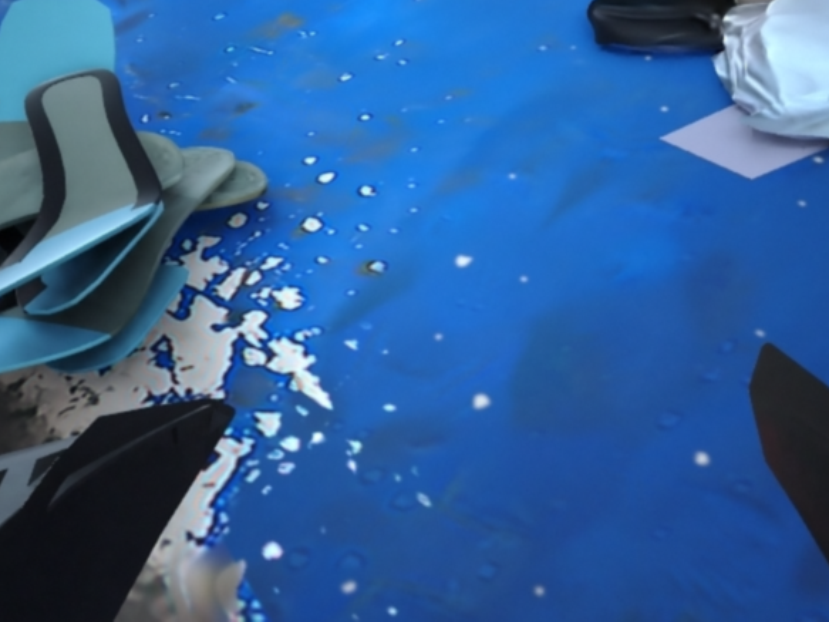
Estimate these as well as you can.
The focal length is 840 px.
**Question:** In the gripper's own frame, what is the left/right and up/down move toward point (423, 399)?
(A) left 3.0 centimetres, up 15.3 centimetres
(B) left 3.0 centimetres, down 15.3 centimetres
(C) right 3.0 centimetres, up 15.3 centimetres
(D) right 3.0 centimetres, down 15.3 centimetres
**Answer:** B

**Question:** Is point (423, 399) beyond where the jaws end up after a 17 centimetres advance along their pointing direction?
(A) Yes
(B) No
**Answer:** A

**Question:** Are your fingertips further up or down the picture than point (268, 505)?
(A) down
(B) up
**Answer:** B

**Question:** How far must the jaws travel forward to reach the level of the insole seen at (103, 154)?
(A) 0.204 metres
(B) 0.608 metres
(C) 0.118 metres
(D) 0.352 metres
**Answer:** D

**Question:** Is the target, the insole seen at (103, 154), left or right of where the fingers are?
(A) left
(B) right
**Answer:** A

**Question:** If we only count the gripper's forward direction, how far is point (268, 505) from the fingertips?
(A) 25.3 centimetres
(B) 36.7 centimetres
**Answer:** A

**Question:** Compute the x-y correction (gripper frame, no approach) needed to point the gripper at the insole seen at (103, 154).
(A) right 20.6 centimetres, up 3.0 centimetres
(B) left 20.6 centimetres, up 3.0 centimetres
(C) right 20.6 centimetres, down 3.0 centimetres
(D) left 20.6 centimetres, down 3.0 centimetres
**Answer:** D

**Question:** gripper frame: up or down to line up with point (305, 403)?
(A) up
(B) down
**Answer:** B

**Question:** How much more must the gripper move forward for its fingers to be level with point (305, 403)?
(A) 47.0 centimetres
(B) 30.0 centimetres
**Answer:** B

